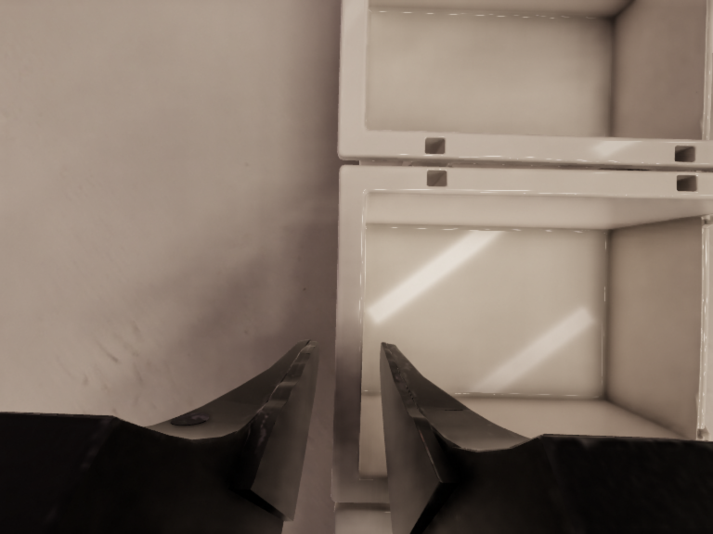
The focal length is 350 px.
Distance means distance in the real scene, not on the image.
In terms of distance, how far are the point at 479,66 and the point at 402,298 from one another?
5.52 inches

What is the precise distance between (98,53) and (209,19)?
0.218 ft

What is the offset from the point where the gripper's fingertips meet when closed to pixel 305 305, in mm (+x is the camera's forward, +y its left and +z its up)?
(62, 25, 6)

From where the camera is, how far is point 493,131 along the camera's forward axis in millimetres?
199

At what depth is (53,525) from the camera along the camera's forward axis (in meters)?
0.025

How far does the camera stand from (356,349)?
12.2 cm

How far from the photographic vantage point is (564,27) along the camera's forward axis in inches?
7.85

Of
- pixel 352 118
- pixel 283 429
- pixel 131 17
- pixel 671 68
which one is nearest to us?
pixel 283 429

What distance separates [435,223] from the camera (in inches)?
7.64

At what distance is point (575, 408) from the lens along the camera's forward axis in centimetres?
18.6

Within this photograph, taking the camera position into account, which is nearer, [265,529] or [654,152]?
[265,529]

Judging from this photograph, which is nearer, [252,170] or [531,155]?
[531,155]

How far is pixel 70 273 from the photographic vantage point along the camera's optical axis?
0.655 feet

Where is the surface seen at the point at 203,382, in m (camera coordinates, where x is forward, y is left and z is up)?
(0.200, 0.088, -0.067)

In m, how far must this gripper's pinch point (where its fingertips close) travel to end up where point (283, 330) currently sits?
0.073

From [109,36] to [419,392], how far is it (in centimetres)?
25.4

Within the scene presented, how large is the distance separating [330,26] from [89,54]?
5.51 inches

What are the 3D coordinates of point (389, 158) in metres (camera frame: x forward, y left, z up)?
(0.125, -0.012, 0.039)

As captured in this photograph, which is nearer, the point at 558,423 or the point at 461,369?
the point at 558,423

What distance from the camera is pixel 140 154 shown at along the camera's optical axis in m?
0.200

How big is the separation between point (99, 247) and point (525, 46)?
27.0 centimetres

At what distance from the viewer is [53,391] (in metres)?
0.200

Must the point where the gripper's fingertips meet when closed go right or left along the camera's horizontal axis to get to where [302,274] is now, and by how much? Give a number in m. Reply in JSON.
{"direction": "left", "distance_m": 0.028}

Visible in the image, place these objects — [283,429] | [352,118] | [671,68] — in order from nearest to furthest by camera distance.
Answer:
[283,429], [352,118], [671,68]

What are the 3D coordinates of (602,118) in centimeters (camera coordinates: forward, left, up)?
(20.0, -14.1, 8.6)

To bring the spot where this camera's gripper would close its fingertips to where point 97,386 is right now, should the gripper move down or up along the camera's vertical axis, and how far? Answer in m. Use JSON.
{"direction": "down", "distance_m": 0.041}

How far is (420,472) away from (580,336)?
0.176 m
